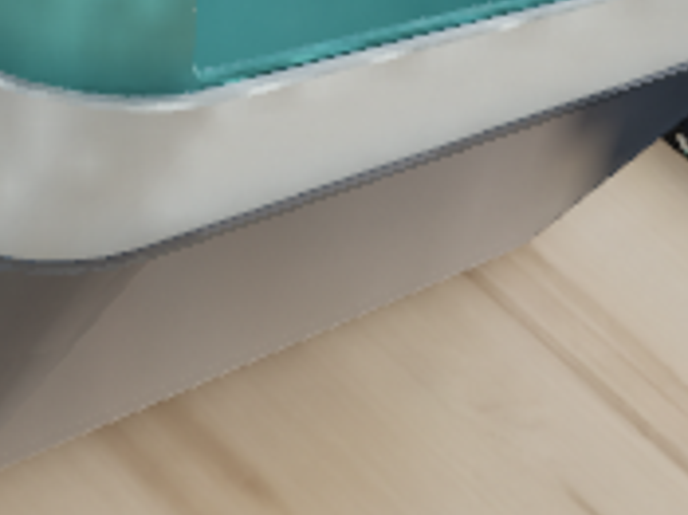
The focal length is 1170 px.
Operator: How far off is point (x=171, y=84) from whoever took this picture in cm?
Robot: 11.3cm
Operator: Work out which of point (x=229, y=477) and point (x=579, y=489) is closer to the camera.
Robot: point (x=229, y=477)
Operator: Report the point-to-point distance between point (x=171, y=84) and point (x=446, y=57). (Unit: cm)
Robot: 3.8cm
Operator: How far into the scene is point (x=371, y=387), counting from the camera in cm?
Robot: 24.3cm
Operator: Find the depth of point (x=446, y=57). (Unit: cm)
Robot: 13.8cm
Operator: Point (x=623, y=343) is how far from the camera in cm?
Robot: 28.0cm
